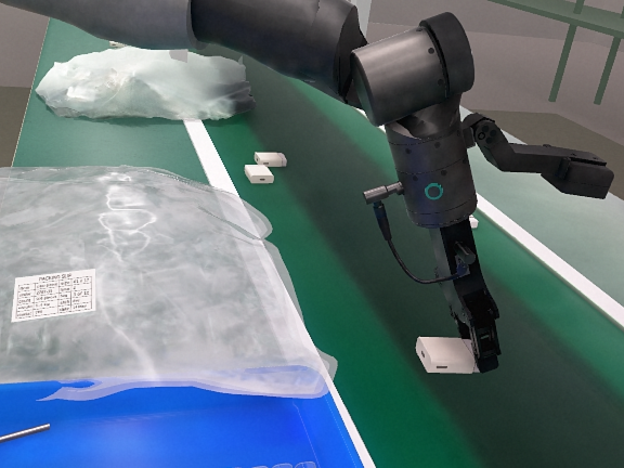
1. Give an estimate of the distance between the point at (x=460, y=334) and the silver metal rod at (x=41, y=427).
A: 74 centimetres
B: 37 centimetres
B: 37 centimetres
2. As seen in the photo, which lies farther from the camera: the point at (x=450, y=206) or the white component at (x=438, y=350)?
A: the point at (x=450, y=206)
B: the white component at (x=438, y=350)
B: the white component at (x=438, y=350)
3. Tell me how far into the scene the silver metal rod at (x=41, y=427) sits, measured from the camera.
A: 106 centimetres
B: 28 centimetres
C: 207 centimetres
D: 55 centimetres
D: 55 centimetres
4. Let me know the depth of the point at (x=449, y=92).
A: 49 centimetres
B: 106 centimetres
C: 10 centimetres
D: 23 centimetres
A: 49 centimetres
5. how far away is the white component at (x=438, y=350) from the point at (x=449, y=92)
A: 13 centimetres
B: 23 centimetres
B: 23 centimetres
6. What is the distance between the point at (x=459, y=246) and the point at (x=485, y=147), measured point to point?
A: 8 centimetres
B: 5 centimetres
A: 8 centimetres
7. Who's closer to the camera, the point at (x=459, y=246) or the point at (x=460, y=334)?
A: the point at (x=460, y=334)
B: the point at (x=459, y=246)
B: the point at (x=459, y=246)
